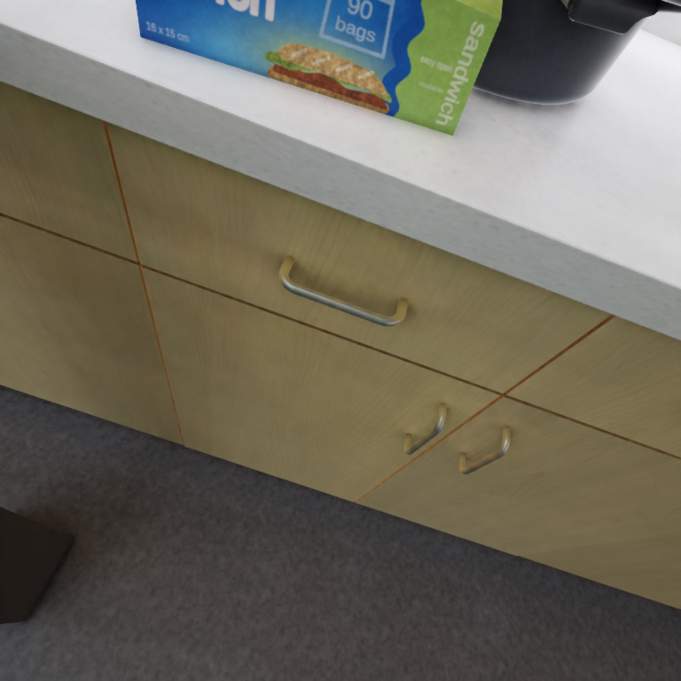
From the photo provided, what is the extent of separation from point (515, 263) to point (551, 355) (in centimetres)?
13.6

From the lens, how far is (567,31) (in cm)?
26.2

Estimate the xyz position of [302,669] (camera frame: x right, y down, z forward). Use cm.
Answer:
(-7.3, 63.9, 76.6)

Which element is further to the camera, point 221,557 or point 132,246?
point 221,557

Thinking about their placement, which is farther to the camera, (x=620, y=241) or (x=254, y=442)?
(x=254, y=442)

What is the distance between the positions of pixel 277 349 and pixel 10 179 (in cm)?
27.2

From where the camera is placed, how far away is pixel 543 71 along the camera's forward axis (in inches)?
11.10

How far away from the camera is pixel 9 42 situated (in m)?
0.204

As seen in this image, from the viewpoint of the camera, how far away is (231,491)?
90.4 cm

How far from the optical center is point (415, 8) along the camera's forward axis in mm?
206

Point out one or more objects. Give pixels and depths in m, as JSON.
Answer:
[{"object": "door", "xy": [617, 566], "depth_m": 0.752}]

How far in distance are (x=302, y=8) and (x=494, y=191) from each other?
142mm

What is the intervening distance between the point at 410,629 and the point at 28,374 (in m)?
0.911

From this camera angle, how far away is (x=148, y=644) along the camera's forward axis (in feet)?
2.397

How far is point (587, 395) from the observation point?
0.364 m

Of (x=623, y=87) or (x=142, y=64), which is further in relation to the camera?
(x=623, y=87)

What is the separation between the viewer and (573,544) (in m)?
0.708

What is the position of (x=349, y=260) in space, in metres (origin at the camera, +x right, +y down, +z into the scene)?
(0.007, -0.062, 0.304)
